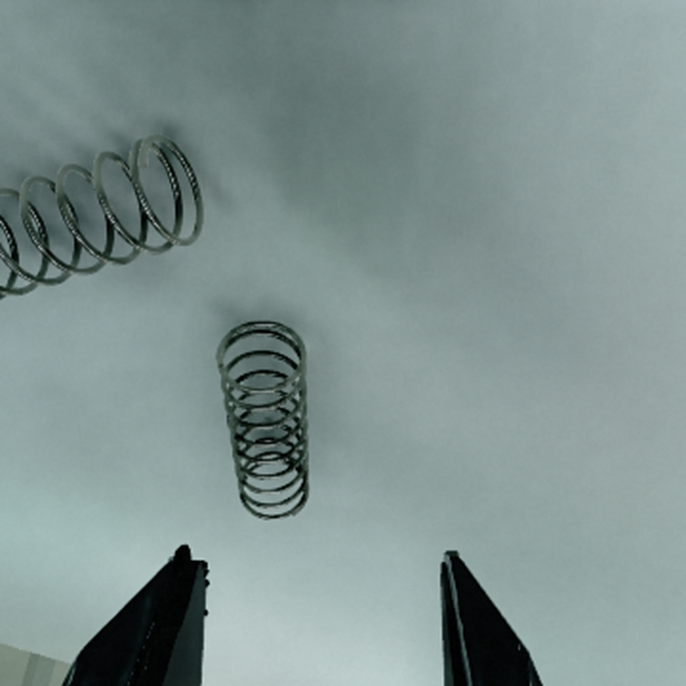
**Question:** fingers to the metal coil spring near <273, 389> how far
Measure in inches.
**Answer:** 1.2 inches in a straight line.

